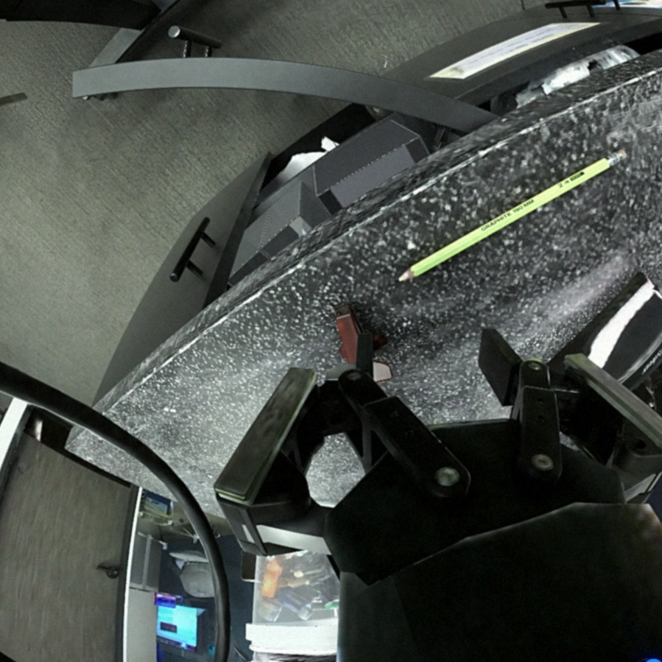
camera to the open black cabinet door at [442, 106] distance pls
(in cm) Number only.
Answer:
16.7
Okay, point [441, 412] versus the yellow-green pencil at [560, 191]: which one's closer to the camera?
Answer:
yellow-green pencil at [560, 191]
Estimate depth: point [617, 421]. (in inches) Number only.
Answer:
3.2
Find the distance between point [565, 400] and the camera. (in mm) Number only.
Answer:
109
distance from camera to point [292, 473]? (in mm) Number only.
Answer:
80
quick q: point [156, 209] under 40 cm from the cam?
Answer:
no
